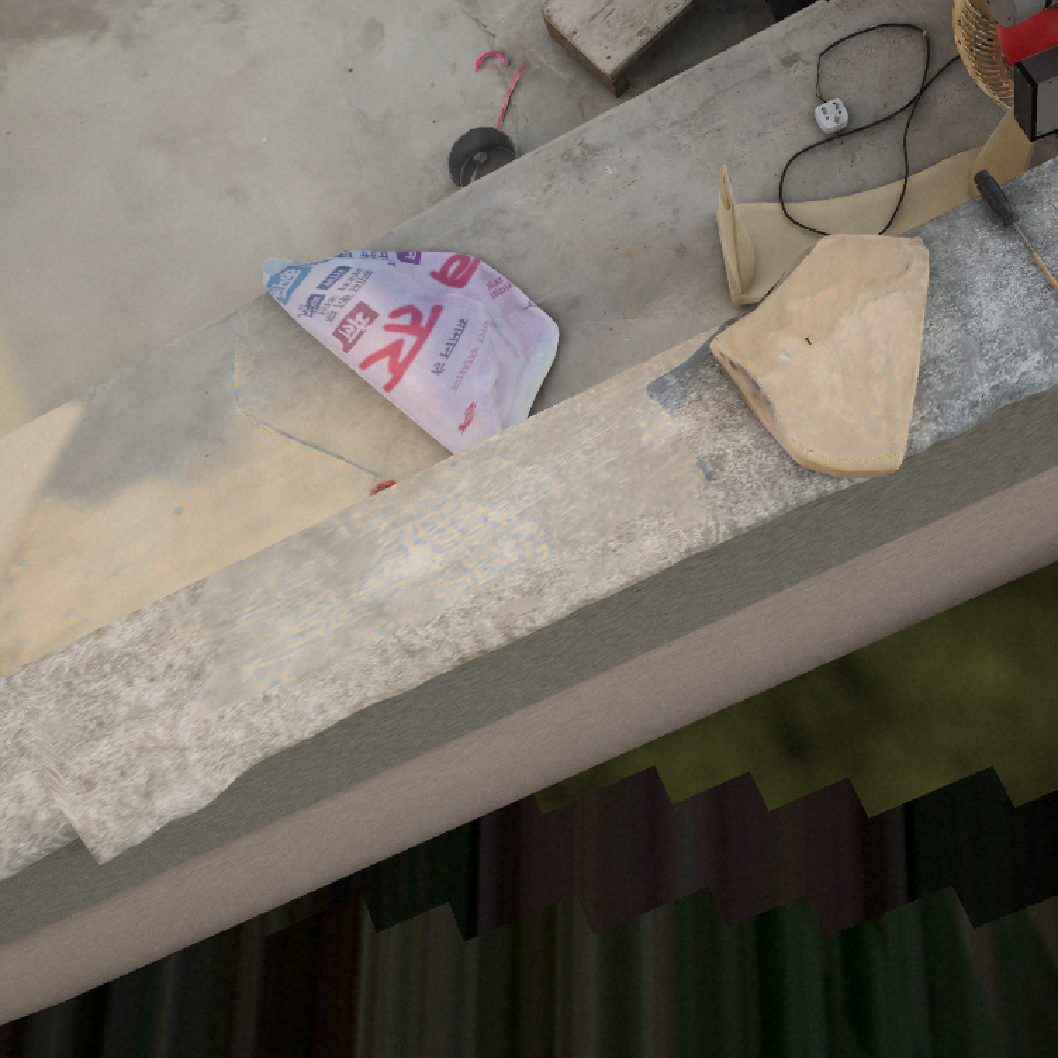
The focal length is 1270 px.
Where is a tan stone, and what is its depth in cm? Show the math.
Location: (846, 296)
Edges: (803, 466), (826, 236)
Size in the image = sqrt((826 - 803)^2 + (466 - 236)^2) = 231 px
Real size ≈ 28.6 cm
Distance = focal length * real size / size in the image = 1270 * 28.6 / 231 = 157.2 cm
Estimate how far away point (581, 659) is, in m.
2.124
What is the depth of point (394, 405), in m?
2.122
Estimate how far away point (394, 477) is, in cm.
209.9
